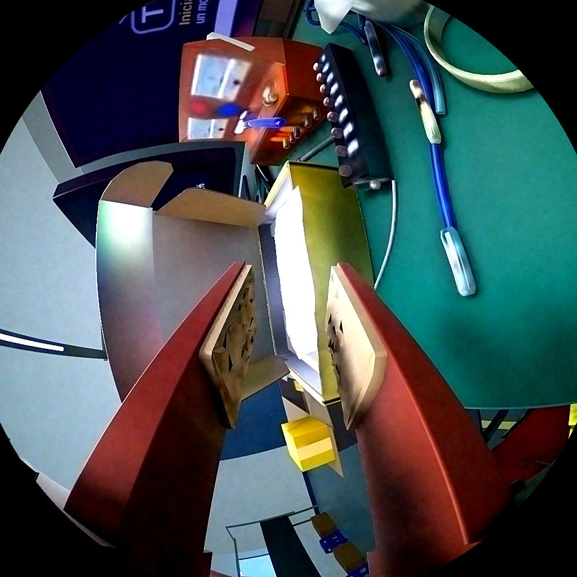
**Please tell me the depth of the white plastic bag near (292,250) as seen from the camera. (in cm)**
The white plastic bag near (292,250) sits about 18.5cm away.

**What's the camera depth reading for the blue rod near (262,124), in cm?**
About 20.4cm.

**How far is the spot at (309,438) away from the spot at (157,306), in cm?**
Looks like 91.5cm.

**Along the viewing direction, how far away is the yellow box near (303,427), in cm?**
I'd say 87.8cm.

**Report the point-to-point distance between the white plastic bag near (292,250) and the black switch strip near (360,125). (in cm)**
Close to 11.9cm.

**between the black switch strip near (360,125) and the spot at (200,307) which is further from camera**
The black switch strip near (360,125).

